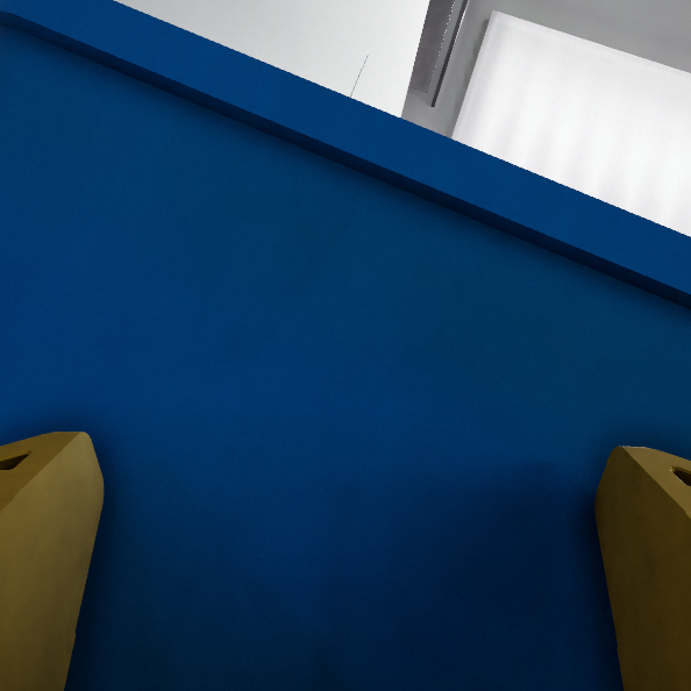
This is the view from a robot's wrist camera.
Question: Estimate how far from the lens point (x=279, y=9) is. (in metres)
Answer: about 0.31 metres

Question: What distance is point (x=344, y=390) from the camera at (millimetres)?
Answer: about 105 millimetres

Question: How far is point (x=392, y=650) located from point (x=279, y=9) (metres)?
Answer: about 0.30 metres

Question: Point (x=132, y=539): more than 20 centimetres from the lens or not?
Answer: nope

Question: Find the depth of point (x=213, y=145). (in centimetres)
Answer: about 11 centimetres

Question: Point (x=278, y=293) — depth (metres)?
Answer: about 0.11 metres

